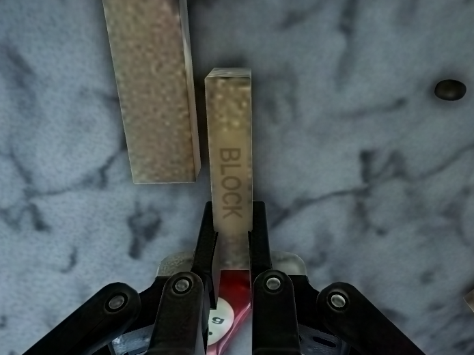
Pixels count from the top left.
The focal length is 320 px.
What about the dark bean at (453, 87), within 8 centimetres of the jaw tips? no
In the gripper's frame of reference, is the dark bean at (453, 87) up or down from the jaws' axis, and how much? 5.7 centimetres up
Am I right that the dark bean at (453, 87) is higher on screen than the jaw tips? yes
